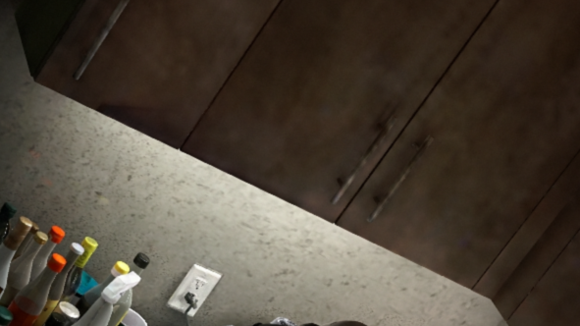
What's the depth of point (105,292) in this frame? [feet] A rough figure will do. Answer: 9
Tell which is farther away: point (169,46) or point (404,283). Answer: point (404,283)
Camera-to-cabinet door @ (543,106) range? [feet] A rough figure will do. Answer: 9
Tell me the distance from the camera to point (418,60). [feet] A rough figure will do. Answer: 9
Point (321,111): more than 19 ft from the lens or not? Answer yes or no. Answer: no
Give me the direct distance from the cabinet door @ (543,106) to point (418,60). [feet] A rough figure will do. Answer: 1
